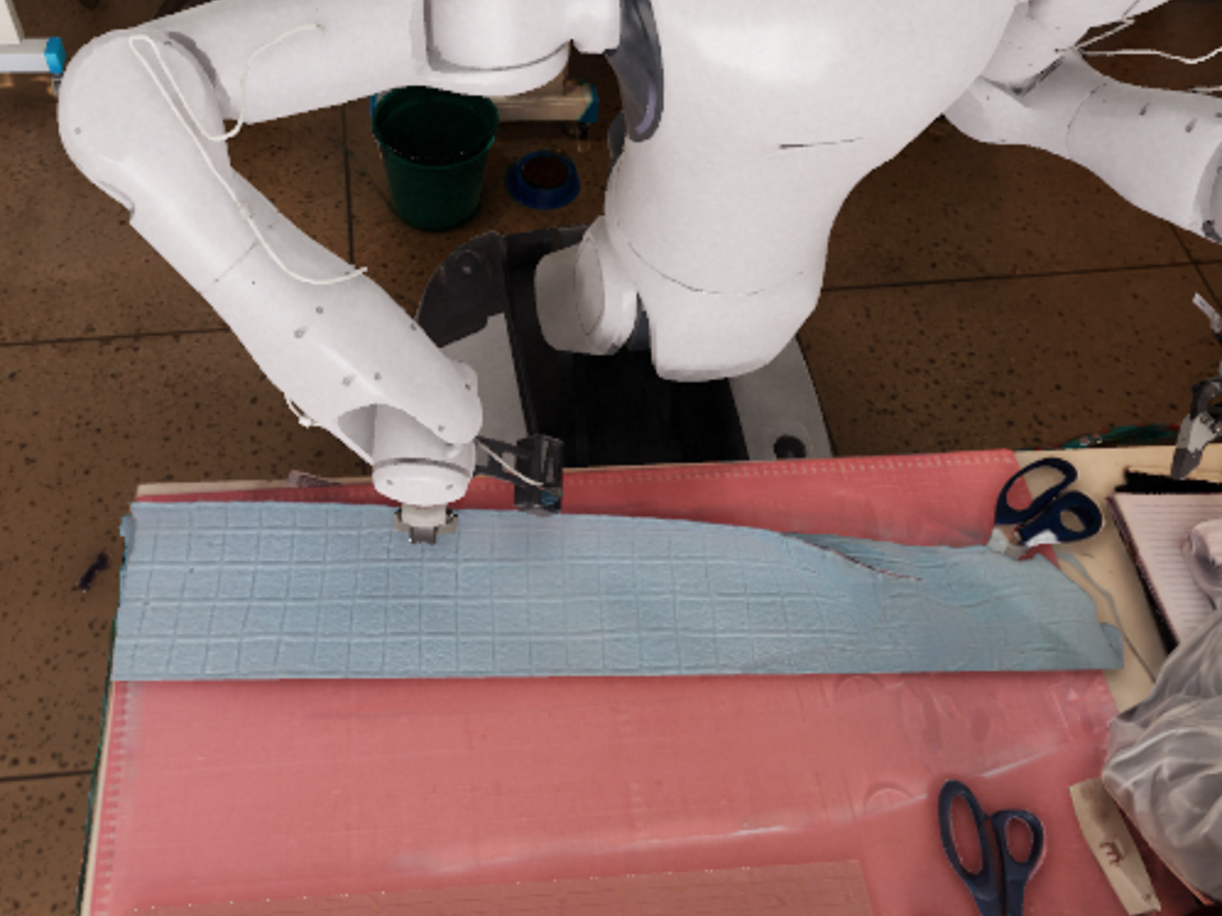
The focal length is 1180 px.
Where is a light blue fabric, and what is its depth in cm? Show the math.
Pixel: (228, 579)
Endpoints: (120, 591), (1074, 581)
Span in the image = √((1074 - 120)² + (591 - 581)²) = 954 px
Physical span ≈ 89.9 cm
Depth = focal length × physical span / span in the image = 1180 × 89.9 / 954 = 111.2 cm
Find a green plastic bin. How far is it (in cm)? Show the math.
Pixel: (422, 162)
Endpoints: (379, 147), (487, 167)
Span in the image = √((487 - 379)² + (167 - 147)²) = 110 px
Physical span ≈ 22.0 cm
Depth = focal length × physical span / span in the image = 1180 × 22.0 / 110 = 236.0 cm
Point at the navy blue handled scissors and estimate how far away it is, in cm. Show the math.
Pixel: (1000, 875)
Endpoints: (947, 858), (1043, 858)
Span in the image = 1043 - 947 = 96 px
Physical span ≈ 7.8 cm
Depth = focal length × physical span / span in the image = 1180 × 7.8 / 96 = 95.9 cm
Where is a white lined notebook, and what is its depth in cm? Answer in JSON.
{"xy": [1174, 586], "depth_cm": 109.8}
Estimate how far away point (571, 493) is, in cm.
118.8
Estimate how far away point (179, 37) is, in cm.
80.6
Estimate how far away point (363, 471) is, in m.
2.09
